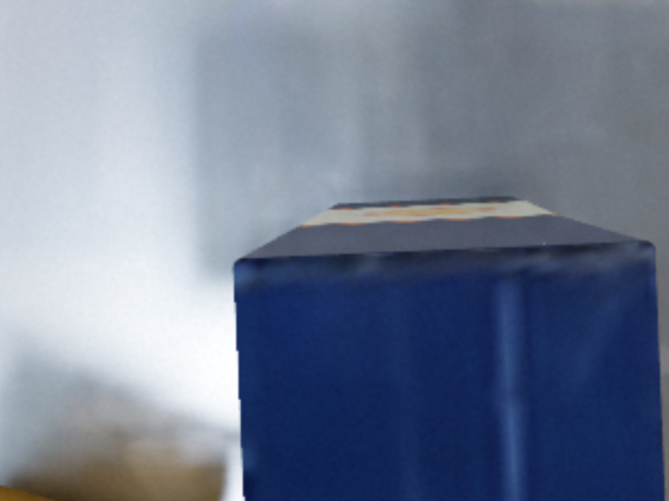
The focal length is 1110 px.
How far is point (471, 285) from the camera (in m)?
0.11
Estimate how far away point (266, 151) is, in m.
0.27
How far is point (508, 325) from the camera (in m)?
0.11
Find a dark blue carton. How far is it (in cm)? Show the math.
Location: (489, 460)
Opposite edges: (242, 490), (664, 473)
Span in pixels = sqrt((664 - 242)^2 + (490 - 473)^2) = 422 px
True span: about 4.3 cm
Distance = focal length * true span / span in pixels = 1110 * 4.3 / 422 = 11.3 cm
